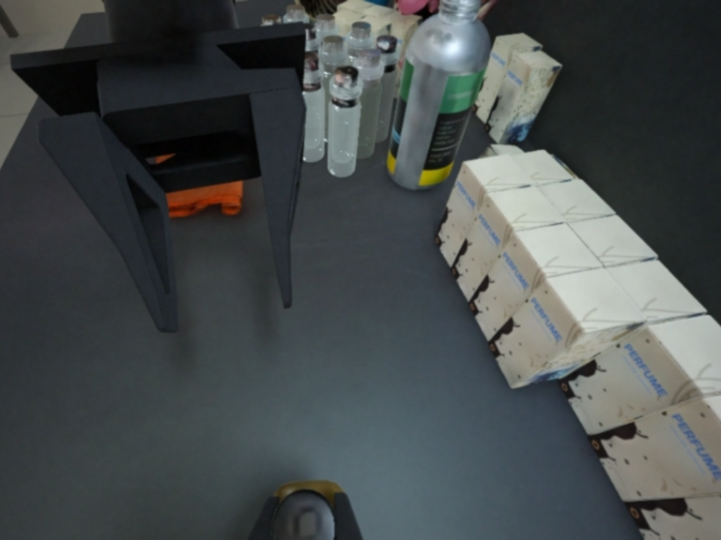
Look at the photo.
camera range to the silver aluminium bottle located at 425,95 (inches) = 12.1
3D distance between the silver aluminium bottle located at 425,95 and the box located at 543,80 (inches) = 6.8
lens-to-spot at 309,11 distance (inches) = 21.6
